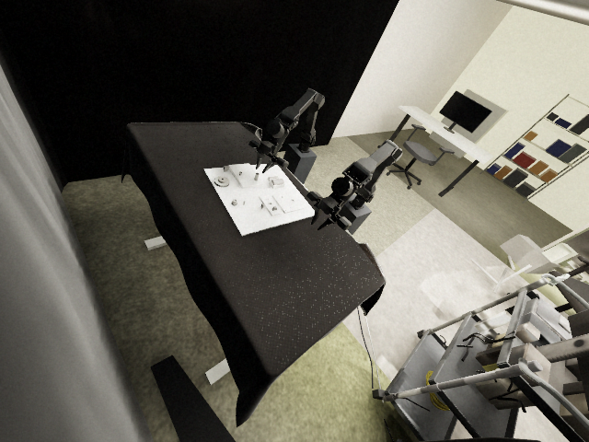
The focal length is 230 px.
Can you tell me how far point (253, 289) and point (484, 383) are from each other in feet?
4.092

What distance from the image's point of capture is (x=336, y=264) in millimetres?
914

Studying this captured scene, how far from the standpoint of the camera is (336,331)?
158.7cm

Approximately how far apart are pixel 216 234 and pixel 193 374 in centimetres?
84.8

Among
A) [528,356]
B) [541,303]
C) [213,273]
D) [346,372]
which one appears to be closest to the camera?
[213,273]

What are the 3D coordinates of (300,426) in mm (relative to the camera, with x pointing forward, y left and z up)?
(1182, -31, -1051)

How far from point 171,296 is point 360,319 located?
1289 millimetres

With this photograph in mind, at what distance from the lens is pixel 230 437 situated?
3.475 ft

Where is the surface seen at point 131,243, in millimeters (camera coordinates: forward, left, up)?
(1505, 1063, -147)

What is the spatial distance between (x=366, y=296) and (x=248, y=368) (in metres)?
0.468

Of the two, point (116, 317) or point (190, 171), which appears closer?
point (190, 171)

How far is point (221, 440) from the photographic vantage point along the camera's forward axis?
3.422ft

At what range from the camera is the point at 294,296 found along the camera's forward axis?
75.9cm

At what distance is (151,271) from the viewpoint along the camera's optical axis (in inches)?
56.49

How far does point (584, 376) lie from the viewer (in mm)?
791

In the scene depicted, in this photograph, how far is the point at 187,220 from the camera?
810 millimetres

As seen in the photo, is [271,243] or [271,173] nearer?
[271,243]

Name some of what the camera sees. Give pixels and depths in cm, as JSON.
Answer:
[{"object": "white task board", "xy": [248, 209], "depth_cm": 94.0}, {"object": "light grey box", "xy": [553, 319], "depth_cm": 104.0}, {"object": "cart", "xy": [429, 408], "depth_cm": 133.5}]
